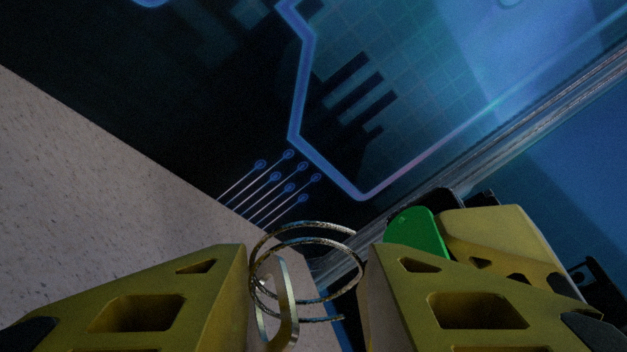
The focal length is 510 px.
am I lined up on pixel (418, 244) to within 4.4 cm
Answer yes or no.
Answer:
No
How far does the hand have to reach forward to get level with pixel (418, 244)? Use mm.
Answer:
57
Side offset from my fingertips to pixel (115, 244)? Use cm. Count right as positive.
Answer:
-17.9
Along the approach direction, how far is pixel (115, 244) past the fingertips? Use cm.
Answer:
29.1
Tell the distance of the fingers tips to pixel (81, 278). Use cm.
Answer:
37.4
